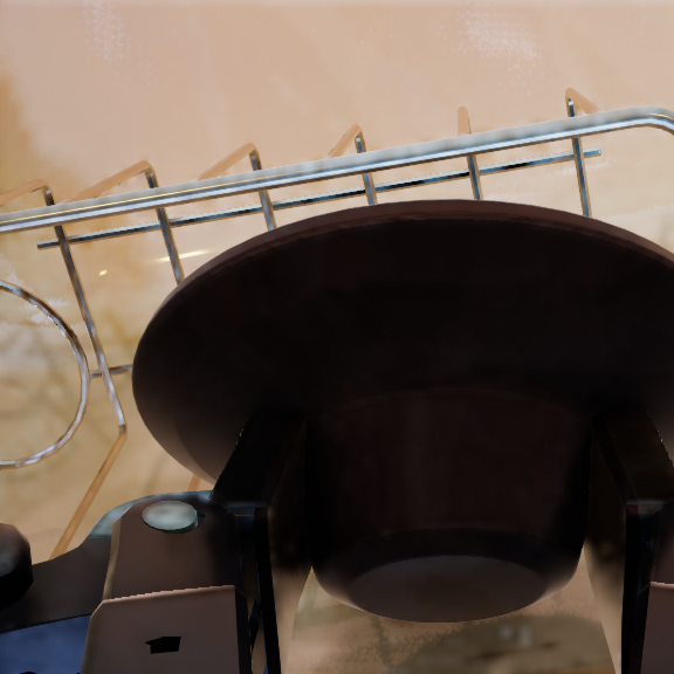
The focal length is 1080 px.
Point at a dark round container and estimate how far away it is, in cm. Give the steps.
Pixel: (406, 396)
Edge pixels: (304, 504), (590, 217)
Apparent span = √((590 - 304)² + (504 - 217)²) = 405 px
Real span ≈ 5.0 cm
Distance from the camera = focal length · real span / apparent span = 1080 · 5.0 / 405 = 13.3 cm
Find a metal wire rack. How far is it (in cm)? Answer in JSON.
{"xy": [496, 138], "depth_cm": 17.3}
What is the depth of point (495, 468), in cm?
12.9
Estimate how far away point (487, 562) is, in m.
0.131
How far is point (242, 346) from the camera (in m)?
0.131
